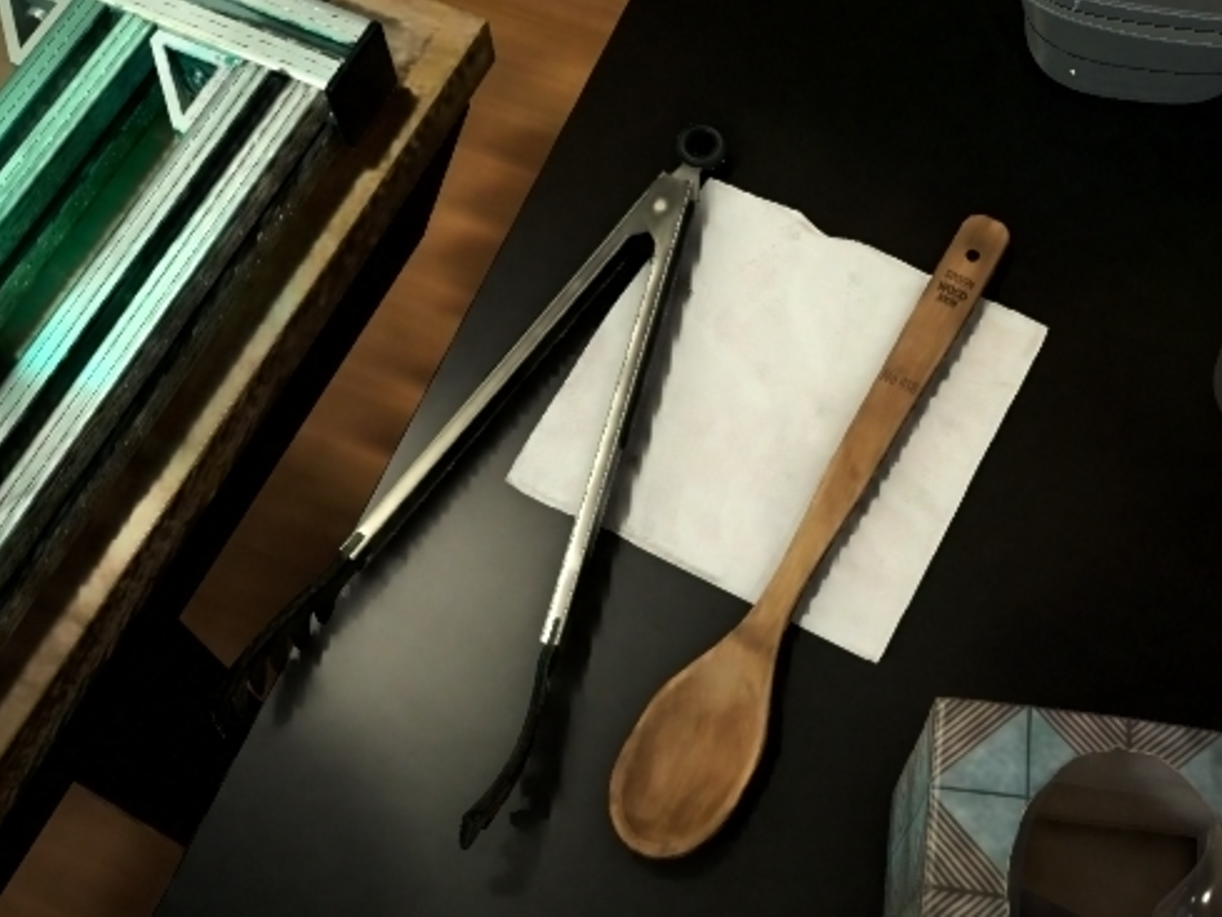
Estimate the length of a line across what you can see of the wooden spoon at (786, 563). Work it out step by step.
True size ≈ 26.2 cm
Opposite edges: (641, 854), (930, 277)
Size in the image = √((930 - 641)² + (854 - 277)²) = 645 px
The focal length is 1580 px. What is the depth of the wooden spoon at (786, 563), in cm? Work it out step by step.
Distance from the camera = focal length · true size / size in the image = 1580 · 26.2 / 645 = 64.2 cm
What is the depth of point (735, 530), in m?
0.626
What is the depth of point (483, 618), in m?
0.613
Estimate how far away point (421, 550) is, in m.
0.625
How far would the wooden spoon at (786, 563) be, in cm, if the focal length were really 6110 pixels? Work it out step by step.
Distance from the camera = focal length · true size / size in the image = 6110 · 26.2 / 645 = 248.2 cm
